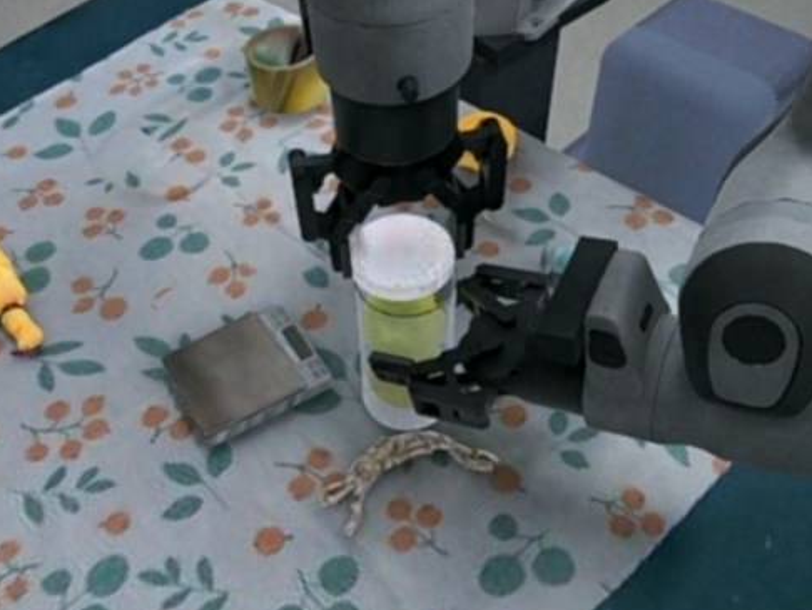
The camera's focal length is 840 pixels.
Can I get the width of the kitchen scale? 0.124 m
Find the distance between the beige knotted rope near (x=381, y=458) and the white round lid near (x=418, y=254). 0.185 m
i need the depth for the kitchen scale 0.728 m
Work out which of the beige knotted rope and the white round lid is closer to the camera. The white round lid
